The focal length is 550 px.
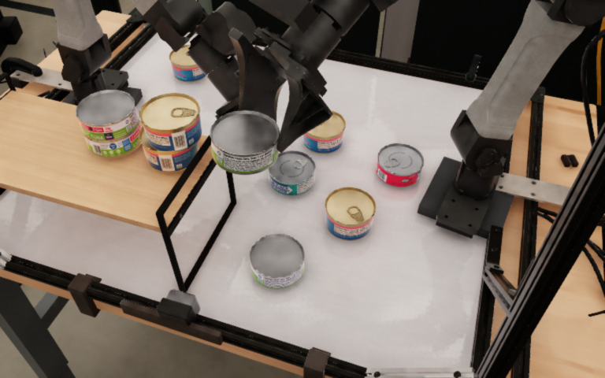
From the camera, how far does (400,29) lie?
2.146m

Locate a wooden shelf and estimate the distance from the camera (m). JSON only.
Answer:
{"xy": [38, 135], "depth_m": 0.876}

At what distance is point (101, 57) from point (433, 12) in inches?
51.53

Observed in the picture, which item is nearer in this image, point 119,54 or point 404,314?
point 404,314

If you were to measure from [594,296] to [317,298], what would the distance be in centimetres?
42.8

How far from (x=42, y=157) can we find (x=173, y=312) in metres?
0.316

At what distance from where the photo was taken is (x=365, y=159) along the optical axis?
1060 millimetres

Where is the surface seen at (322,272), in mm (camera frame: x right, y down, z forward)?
(32, 133, 878)

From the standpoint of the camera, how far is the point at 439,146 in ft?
3.564

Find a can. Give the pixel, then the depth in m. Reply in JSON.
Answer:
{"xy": [287, 187], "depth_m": 0.973}

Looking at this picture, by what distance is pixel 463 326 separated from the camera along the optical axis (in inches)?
32.05

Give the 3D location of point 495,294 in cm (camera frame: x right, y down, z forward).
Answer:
(24.8, 13.5, 71.3)

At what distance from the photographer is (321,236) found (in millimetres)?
929

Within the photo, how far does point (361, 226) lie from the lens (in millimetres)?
898

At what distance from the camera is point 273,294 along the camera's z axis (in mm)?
850

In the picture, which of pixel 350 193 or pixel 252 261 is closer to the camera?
pixel 252 261

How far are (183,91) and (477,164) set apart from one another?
0.656m

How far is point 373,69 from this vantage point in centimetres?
126.7
